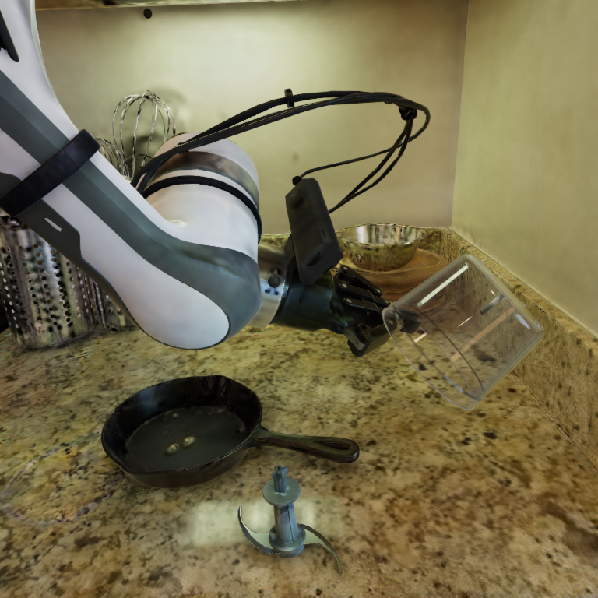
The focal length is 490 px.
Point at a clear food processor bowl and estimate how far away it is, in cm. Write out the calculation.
Location: (466, 347)
Opposite edges: (418, 285), (507, 374)
Size in the image = √((507 - 418)² + (374 - 285)²) = 126 px
Real size ≈ 11.8 cm
Distance from the camera = focal length × real size / size in the image = 490 × 11.8 / 126 = 45.9 cm
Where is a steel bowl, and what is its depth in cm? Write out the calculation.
Location: (395, 241)
Opposite edges: (344, 247), (417, 247)
Size in the image = 417 - 344 = 73 px
Real size ≈ 10.9 cm
Distance from the camera = focal length × real size / size in the image = 490 × 10.9 / 73 = 73.2 cm
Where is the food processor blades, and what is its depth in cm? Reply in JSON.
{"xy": [284, 493], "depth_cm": 35.2}
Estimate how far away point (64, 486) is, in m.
0.449
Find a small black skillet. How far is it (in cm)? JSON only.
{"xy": [200, 444], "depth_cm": 49.0}
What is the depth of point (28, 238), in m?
0.659
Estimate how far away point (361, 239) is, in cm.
81.3
